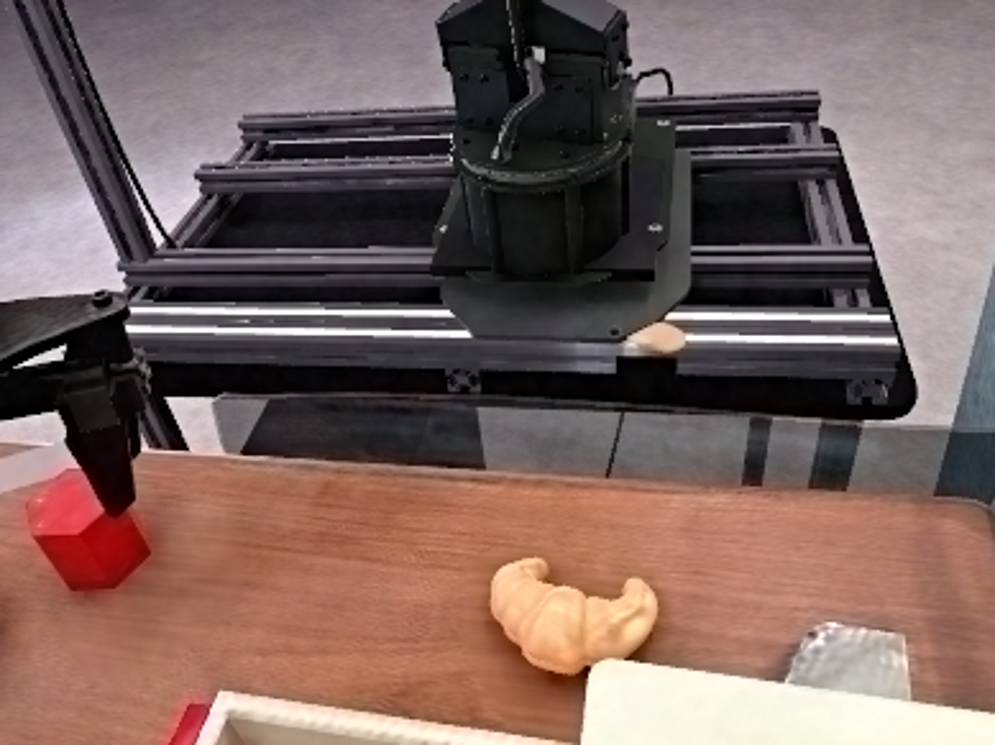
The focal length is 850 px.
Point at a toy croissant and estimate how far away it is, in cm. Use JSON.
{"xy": [602, 631], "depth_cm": 31.6}
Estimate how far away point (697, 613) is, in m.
0.339
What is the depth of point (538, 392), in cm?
51.0
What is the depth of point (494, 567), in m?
0.368
